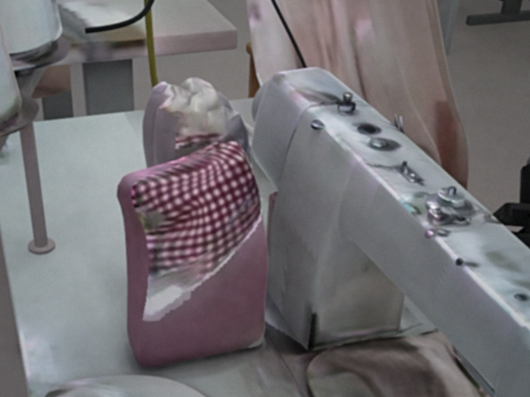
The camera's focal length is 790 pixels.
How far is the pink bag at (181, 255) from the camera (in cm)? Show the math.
True size ≈ 13.2 cm
Edge pixels: (126, 264), (266, 243)
Size in pixels = √((266 − 126)² + (264 − 243)²) = 142 px
Depth = focal length × true size / size in pixels = 790 × 13.2 / 142 = 73.4 cm
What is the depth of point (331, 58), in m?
1.173
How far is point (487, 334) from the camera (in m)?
0.531
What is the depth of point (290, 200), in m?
0.789
